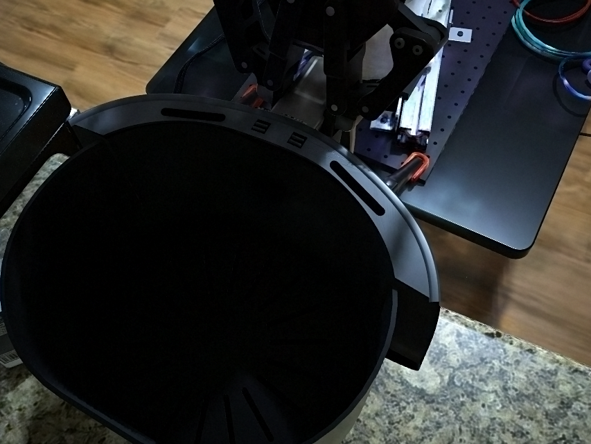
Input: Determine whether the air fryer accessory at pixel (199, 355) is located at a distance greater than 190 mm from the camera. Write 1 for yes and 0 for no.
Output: 1
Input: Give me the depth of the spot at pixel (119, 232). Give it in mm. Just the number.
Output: 461
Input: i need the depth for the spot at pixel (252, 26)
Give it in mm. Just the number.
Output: 393
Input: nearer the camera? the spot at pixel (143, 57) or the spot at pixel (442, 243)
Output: spot at pixel (442, 243)
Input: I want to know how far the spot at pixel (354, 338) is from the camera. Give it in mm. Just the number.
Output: 443
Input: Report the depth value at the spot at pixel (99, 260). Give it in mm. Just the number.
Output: 458
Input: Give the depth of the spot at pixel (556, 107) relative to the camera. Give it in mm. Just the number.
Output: 925
